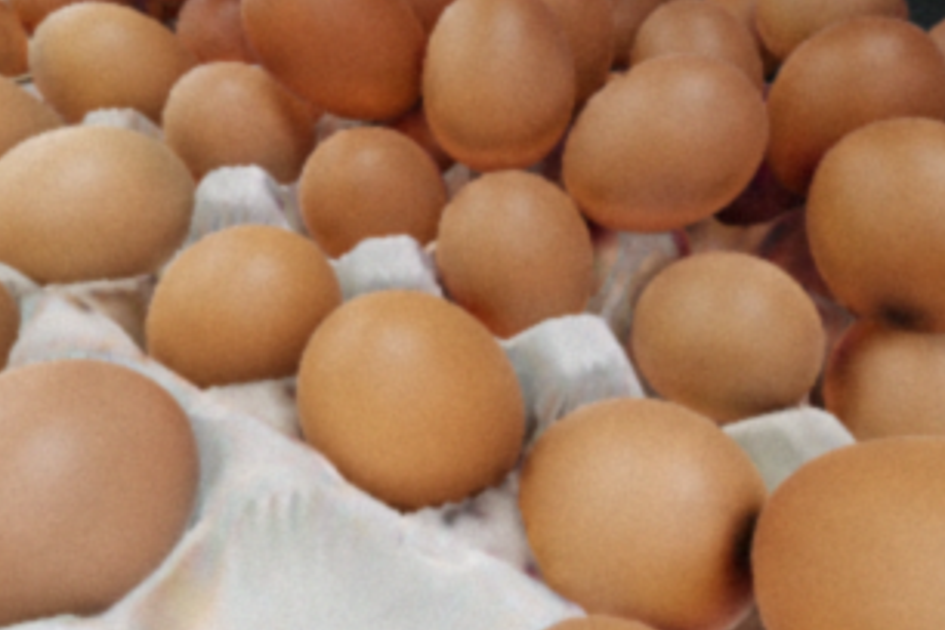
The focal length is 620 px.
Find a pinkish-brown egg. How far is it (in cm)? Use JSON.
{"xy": [23, 449], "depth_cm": 8.2}
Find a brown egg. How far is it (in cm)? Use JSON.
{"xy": [112, 223], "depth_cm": 14.1}
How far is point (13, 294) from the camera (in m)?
0.132
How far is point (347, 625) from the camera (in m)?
0.111
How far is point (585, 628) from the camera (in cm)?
7.6
